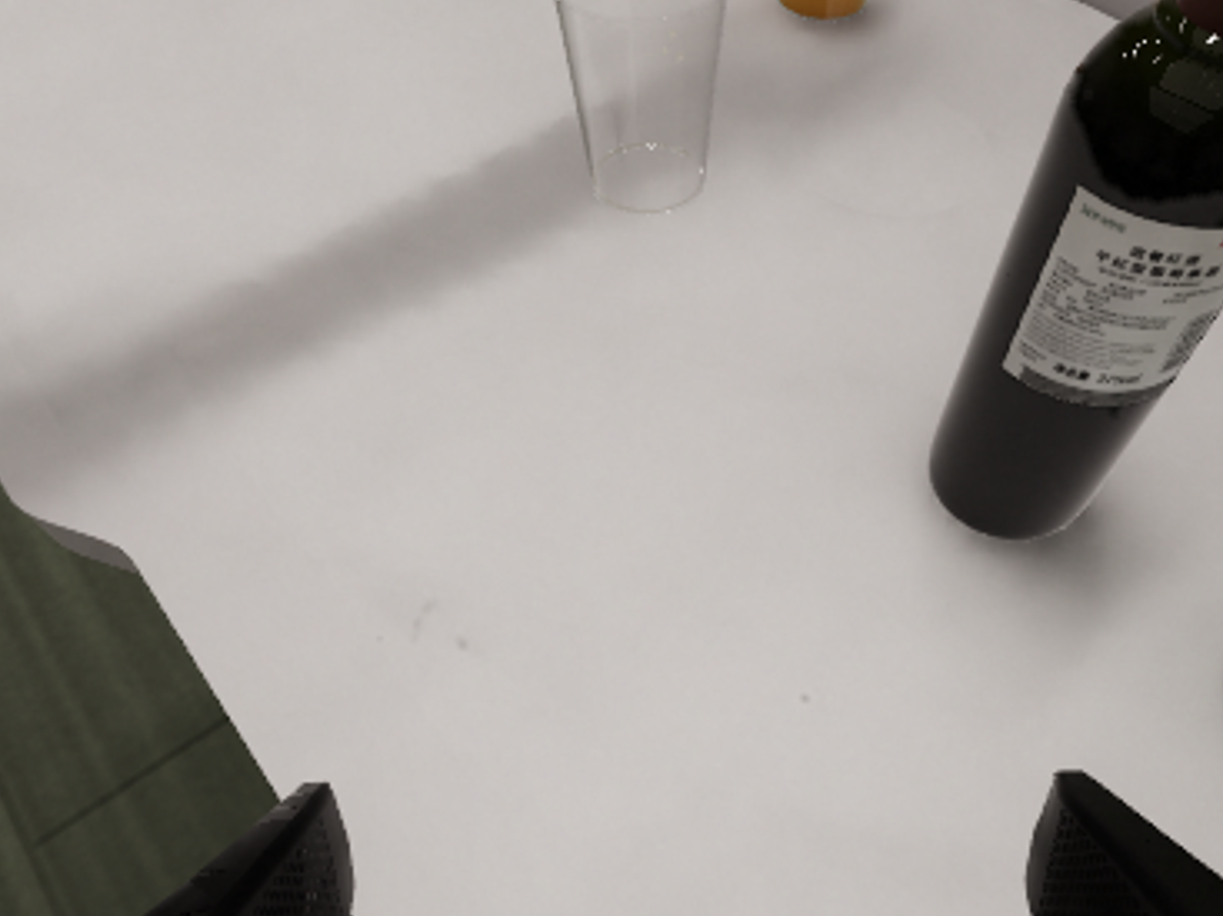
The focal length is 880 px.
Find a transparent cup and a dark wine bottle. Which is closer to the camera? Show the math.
Transparent cup: pixel (651, 148), depth: about 38.2 cm
Dark wine bottle: pixel (1061, 351), depth: about 24.3 cm
Comparison: 24.3 < 38.2
Answer: dark wine bottle
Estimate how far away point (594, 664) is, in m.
0.30
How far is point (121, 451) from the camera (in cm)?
34.6
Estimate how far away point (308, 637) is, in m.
0.30
